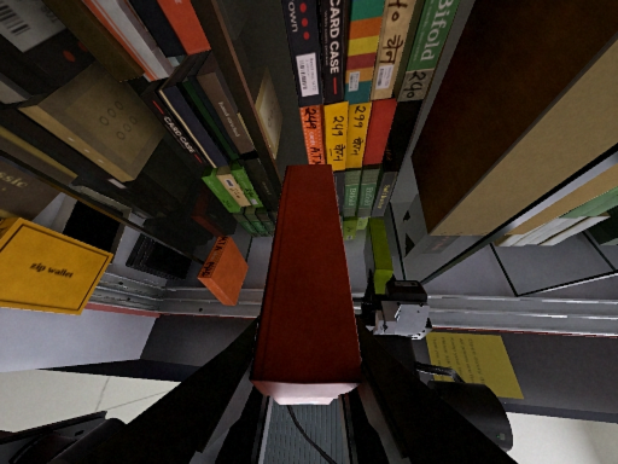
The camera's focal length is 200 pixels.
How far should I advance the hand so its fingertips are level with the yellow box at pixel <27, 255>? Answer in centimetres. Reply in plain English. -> Depth-wise, along the approach, the yellow box at pixel <27, 255> lies in front of the fingers by 16.5 centimetres.
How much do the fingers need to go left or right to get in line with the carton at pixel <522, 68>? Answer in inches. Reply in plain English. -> The side-to-side move that centers the gripper on the carton at pixel <522, 68> is 7.2 inches to the right.
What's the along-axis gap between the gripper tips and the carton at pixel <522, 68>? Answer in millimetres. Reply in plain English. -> Depth-wise, along the approach, the carton at pixel <522, 68> lies in front of the fingers by 146 millimetres.
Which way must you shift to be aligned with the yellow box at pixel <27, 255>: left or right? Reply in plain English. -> Aligning the TCP with the yellow box at pixel <27, 255> requires a shift to the left.
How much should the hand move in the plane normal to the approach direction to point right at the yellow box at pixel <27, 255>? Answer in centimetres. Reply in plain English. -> The in-plane displacement from the gripper axis to the yellow box at pixel <27, 255> amounts to 38.0 centimetres to the left and 6.3 centimetres down.
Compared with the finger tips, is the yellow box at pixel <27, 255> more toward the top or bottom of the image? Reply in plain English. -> The yellow box at pixel <27, 255> is nearer the top of the image than the finger tips.
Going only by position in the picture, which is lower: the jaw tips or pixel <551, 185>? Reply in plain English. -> In the picture, the jaw tips appear lower than pixel <551, 185>.
